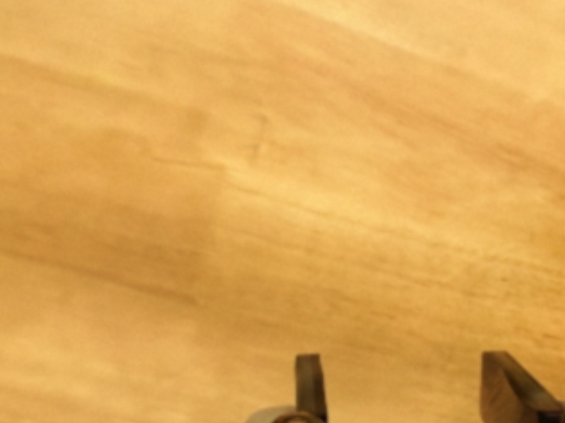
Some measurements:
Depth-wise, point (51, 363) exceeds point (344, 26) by 0.042 m.
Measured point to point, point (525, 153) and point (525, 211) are 0.030 m apart.
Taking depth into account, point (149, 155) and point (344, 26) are 0.107 m apart.
